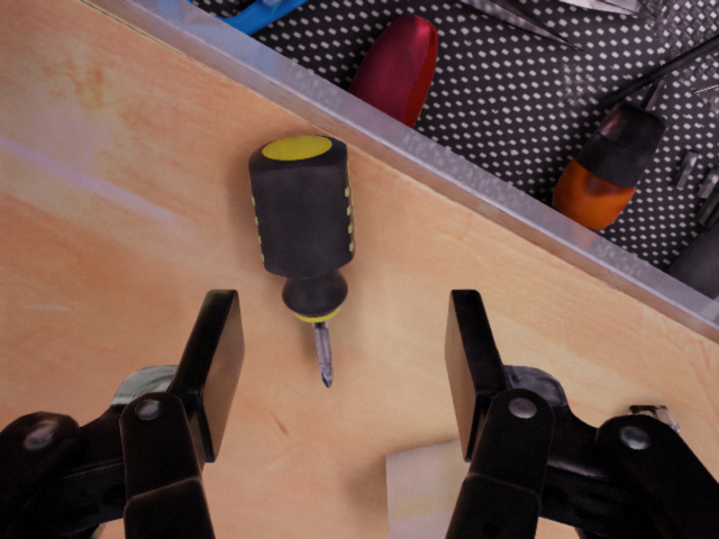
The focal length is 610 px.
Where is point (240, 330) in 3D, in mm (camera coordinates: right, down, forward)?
(-30, 16, 156)

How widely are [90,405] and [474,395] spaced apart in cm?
20.0

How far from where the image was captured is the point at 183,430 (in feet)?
0.35

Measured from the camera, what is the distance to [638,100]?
31.4 cm

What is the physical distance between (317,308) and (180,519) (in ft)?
0.38

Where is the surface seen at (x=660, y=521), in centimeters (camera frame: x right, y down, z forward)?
(4.8, 4.0, 9.6)

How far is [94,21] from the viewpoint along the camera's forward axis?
0.18 m

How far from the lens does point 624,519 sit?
4.35 inches

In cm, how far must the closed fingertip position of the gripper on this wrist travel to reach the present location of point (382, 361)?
9.3

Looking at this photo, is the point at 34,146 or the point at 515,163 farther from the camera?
the point at 515,163

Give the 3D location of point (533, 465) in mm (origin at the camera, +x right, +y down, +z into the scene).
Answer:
(29, 33, 103)

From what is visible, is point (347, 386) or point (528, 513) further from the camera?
point (347, 386)

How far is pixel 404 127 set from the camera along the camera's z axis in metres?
0.25

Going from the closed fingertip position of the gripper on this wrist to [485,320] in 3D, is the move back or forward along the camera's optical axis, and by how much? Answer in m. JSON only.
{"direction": "back", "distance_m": 0.022}

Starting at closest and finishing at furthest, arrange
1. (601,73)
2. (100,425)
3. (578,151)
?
1. (100,425)
2. (601,73)
3. (578,151)

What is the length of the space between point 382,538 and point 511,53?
0.25 meters

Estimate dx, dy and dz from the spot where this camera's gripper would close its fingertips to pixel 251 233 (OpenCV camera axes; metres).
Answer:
(-0.035, -0.025, 0.058)

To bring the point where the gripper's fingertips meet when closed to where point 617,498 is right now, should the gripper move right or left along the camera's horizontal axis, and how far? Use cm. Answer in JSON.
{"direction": "right", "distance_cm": 5.0}

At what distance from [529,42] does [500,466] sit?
253 mm

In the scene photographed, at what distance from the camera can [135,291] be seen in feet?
0.76

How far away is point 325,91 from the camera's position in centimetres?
23.2

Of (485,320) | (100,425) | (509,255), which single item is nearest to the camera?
(100,425)

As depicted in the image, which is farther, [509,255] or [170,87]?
[509,255]

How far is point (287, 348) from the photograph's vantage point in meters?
0.24

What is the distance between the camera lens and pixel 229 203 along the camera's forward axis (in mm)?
212

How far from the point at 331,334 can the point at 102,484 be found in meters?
0.14
